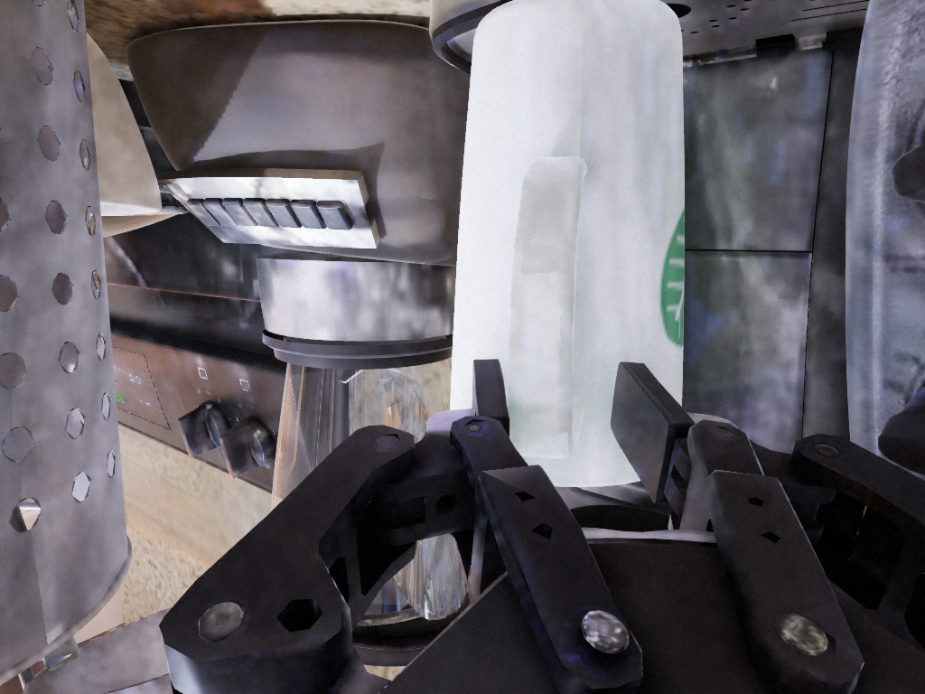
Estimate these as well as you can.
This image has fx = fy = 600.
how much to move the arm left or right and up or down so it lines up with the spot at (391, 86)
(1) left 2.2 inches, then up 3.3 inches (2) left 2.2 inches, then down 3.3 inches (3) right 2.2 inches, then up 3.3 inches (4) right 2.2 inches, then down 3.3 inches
1
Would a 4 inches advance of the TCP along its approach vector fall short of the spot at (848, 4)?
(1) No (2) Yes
1
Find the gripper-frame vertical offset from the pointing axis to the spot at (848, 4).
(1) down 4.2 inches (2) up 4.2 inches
2
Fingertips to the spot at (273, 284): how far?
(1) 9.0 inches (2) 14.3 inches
1
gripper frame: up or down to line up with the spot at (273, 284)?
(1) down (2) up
1
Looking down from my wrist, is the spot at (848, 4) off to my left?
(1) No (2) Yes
1
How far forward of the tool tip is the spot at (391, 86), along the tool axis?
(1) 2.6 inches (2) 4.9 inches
2
